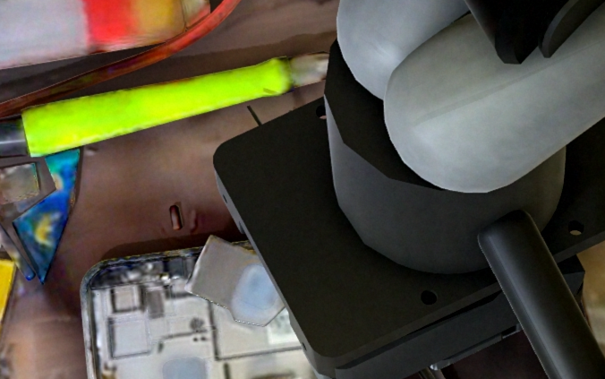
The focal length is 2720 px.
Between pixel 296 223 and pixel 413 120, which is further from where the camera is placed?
pixel 296 223

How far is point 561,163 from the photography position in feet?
2.114

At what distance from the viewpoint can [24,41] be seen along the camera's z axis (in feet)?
2.742

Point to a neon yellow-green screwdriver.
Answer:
[63, 128]

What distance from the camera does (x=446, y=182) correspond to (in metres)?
0.610

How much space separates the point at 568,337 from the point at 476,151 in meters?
0.056

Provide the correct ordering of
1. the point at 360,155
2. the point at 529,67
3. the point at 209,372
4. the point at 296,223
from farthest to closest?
the point at 209,372 > the point at 296,223 > the point at 360,155 > the point at 529,67

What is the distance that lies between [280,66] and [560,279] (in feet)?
0.726

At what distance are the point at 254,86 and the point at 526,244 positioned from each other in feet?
0.715

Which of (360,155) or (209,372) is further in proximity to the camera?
(209,372)

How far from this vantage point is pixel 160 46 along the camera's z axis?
842 mm

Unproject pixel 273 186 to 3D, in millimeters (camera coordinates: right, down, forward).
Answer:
(-7, -1, 669)

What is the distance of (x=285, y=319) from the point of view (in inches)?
31.66

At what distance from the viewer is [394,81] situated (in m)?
0.610

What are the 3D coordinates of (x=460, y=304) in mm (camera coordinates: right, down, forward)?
(38, 28, 655)

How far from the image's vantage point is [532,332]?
0.630m

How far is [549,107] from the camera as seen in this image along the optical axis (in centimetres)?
58.2

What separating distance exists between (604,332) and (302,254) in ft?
0.545
